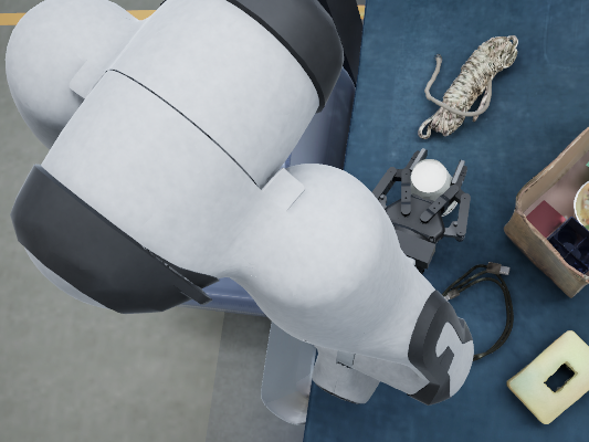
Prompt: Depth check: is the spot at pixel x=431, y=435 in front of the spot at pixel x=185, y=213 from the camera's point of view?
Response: no

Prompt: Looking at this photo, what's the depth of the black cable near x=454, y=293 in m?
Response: approx. 0.87 m

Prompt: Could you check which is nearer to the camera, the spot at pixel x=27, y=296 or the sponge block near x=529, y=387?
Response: the sponge block near x=529, y=387

